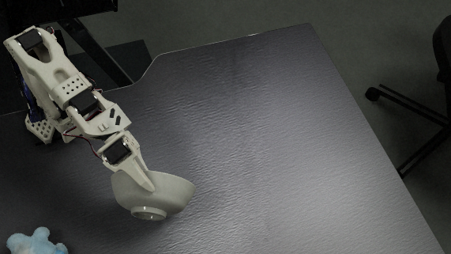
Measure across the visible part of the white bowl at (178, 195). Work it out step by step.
Actual span ≈ 12.2 cm
Edge pixels: (112, 191), (191, 199)
Apparent span = √((191 − 112)² + (199 − 191)²) = 79 px
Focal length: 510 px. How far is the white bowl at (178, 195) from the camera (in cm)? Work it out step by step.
Depth = focal length × actual span / apparent span = 510 × 12.2 / 79 = 78.8 cm
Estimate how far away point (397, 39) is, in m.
2.25
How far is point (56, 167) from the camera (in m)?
0.89
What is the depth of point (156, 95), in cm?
100.5
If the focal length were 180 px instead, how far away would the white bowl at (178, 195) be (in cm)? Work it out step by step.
Depth = focal length × actual span / apparent span = 180 × 12.2 / 79 = 27.8 cm
